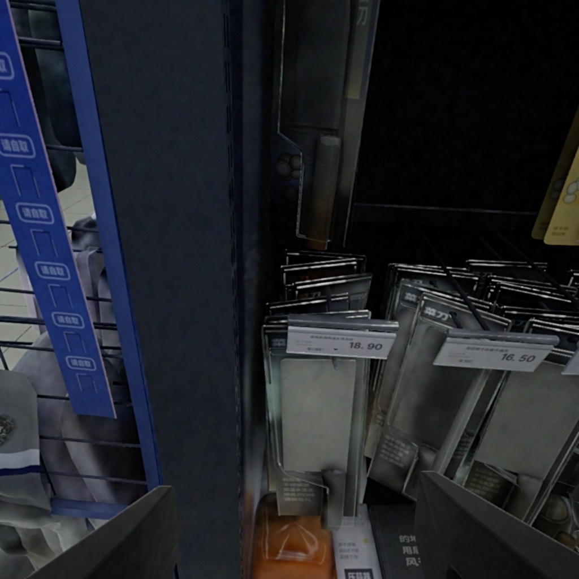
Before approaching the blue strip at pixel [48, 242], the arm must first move 0.180 m left and 0.023 m up.
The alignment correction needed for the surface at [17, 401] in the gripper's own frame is 0.265 m left and 0.138 m down.
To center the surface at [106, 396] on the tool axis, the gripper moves 0.172 m left and 0.126 m down.
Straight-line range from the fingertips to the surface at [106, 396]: 0.354 m.
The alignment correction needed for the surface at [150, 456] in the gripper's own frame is 0.146 m left and 0.207 m down.
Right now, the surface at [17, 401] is 0.420 m from the gripper tips.
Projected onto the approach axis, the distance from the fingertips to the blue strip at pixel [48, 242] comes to 0.238 m.
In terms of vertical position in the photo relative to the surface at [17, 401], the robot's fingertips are further down.
